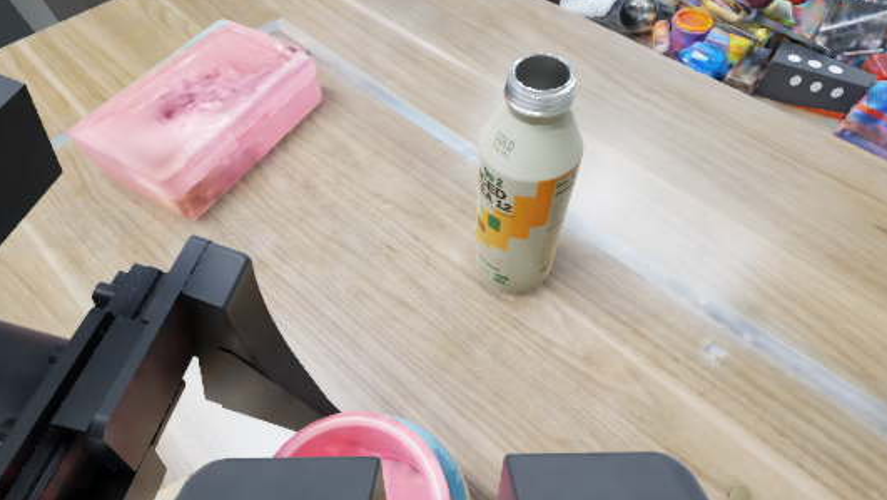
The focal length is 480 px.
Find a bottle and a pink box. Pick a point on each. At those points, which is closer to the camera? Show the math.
Bottle: at (520, 226), depth ~ 32.3 cm
Pink box: at (229, 104), depth ~ 44.6 cm
Depths: 32.3 < 44.6
Closer to the camera: bottle
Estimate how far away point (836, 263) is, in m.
0.41
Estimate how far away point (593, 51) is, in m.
0.56
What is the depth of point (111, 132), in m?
0.43
